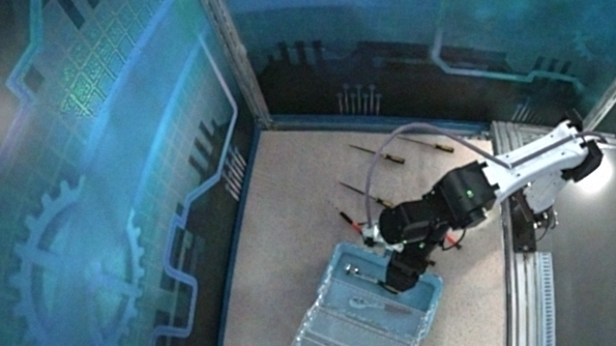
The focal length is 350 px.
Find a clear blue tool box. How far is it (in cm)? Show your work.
Position in the image: (340, 341)
Edge pixels: (316, 298), (419, 342)
Size in the image = √((419 - 316)² + (342 - 298)²) = 112 px
True size ≈ 24.2 cm
Distance = focal length · true size / size in the image = 350 · 24.2 / 112 = 75.6 cm
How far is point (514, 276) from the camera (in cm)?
81.3
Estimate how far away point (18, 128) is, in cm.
27.5
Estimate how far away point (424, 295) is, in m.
0.82
